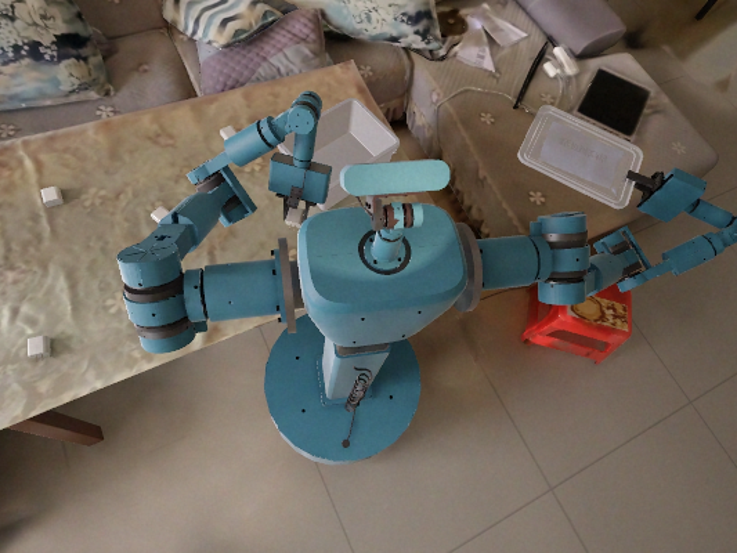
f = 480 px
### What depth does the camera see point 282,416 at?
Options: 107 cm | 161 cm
161 cm

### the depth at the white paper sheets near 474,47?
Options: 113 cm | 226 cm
226 cm

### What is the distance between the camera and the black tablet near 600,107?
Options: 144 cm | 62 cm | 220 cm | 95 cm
220 cm

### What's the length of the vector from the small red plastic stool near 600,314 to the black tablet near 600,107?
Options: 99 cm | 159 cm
99 cm

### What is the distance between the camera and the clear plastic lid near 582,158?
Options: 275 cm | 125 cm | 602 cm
125 cm

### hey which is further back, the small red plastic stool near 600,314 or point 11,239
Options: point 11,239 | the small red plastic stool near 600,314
the small red plastic stool near 600,314

